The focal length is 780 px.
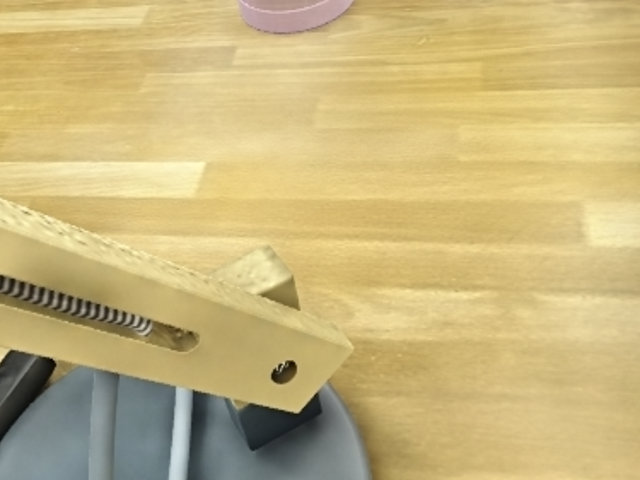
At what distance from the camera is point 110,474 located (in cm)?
20.7

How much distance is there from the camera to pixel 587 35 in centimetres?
44.0

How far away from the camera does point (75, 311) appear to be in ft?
0.59

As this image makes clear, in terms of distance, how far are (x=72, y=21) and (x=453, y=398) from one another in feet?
1.27

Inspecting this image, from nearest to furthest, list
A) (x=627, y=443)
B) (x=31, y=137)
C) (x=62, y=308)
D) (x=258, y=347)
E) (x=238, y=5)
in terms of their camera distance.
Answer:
(x=62, y=308)
(x=258, y=347)
(x=627, y=443)
(x=31, y=137)
(x=238, y=5)

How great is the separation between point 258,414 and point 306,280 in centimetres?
9.3

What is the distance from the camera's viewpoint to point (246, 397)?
0.762 feet

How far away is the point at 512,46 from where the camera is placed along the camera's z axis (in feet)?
1.45

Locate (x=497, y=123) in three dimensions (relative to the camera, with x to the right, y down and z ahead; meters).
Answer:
(0.089, -0.058, 0.400)

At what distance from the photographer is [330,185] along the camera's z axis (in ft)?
1.27

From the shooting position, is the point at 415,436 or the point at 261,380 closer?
the point at 261,380

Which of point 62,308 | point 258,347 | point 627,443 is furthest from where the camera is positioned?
point 627,443

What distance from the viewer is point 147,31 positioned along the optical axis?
511 mm

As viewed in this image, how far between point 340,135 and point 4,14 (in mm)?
301

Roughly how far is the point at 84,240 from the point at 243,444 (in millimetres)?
134

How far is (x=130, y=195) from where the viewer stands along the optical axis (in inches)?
15.78

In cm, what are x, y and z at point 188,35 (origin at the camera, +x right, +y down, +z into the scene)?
(-8.5, -13.2, 50.0)

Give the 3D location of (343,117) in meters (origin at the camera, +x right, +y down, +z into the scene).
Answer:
(0.012, -0.066, 0.421)

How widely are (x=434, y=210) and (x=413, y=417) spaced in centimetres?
10.8

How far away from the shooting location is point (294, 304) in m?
0.24

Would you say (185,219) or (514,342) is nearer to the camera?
(514,342)

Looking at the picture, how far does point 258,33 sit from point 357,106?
0.342 ft

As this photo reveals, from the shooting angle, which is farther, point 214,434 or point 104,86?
point 104,86
